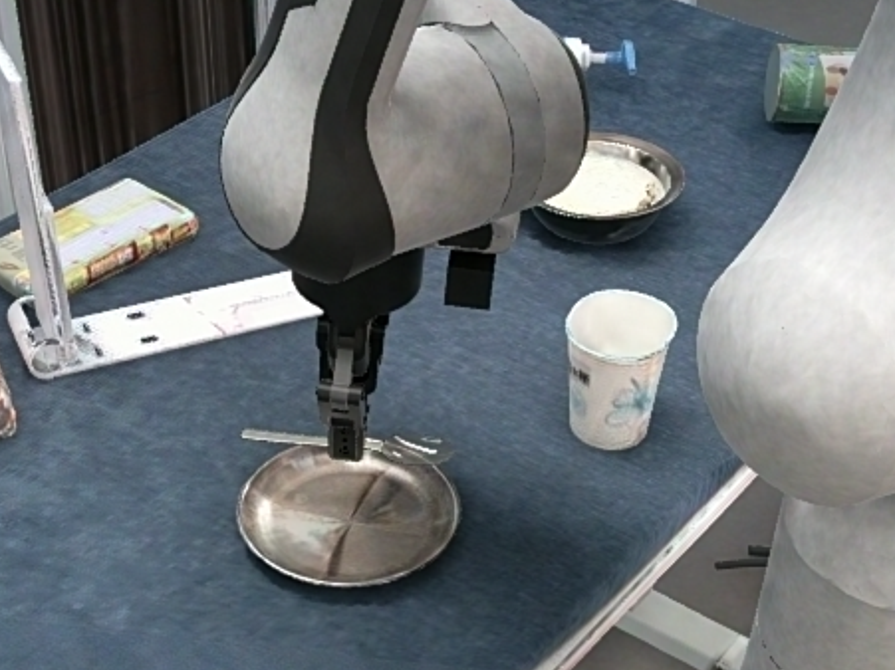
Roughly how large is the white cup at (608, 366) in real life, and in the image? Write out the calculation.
Physical size: about 10.5 cm
Opposite edges: (586, 443), (630, 291)
Apparent size = sqrt((630 - 586)^2 + (443 - 291)^2) = 158 px
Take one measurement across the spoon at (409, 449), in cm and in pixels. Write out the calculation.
Physical size: about 5.0 cm
Opposite edges: (373, 449), (453, 449)
Apparent size = 453 - 373 = 80 px
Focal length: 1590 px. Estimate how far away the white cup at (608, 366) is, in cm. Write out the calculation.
Distance from the camera = focal length * physical size / apparent size = 1590 * 10.5 / 158 = 105.7 cm
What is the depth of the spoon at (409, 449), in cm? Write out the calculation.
Distance from the camera = focal length * physical size / apparent size = 1590 * 5.0 / 80 = 99.4 cm
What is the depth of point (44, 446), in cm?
104.5
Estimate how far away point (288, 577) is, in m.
0.963
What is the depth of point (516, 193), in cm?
74.5
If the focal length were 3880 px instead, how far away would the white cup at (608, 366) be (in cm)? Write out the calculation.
Distance from the camera = focal length * physical size / apparent size = 3880 * 10.5 / 158 = 257.8 cm
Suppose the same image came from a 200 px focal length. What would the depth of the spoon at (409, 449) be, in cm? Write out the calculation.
Distance from the camera = focal length * physical size / apparent size = 200 * 5.0 / 80 = 12.5 cm
